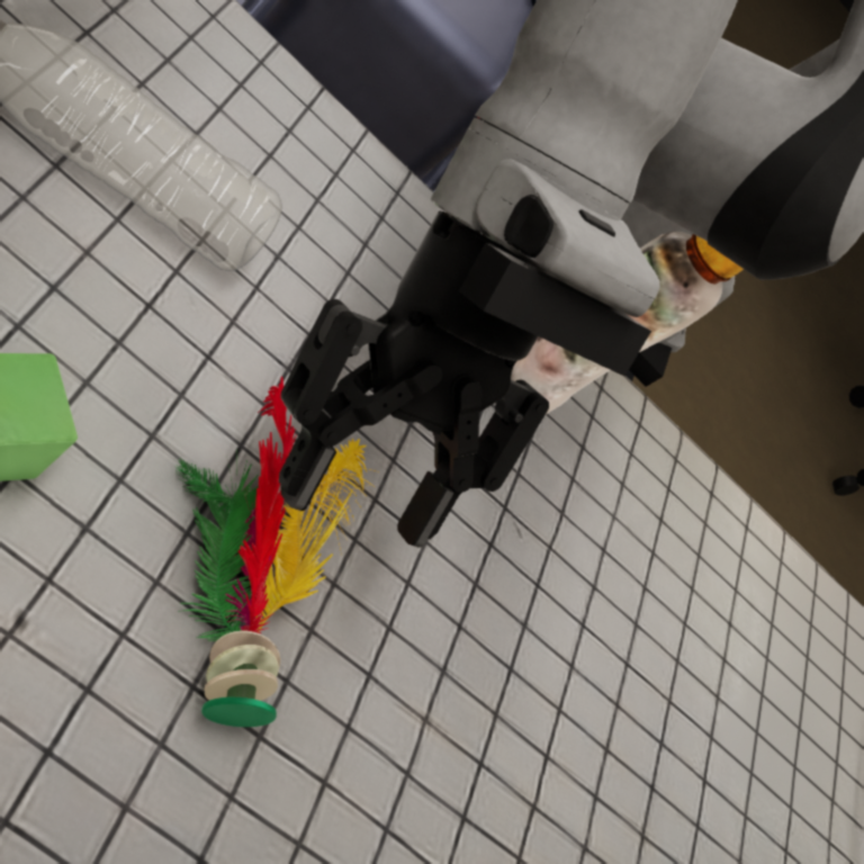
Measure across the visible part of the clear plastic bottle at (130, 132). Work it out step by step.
Actual size ≈ 5.7 cm
Endpoints: (98, 178), (153, 102)
Size in pixels = √((153 - 98)² + (178 - 102)²) = 94 px
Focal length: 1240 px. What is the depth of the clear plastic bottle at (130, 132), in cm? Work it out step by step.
Depth = focal length × actual size / size in pixels = 1240 × 5.7 / 94 = 75.2 cm
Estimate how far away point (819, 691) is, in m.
1.060
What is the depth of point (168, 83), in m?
0.858
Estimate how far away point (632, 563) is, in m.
0.966
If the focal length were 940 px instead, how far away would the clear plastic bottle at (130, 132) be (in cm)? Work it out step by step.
Depth = focal length × actual size / size in pixels = 940 × 5.7 / 94 = 57.0 cm
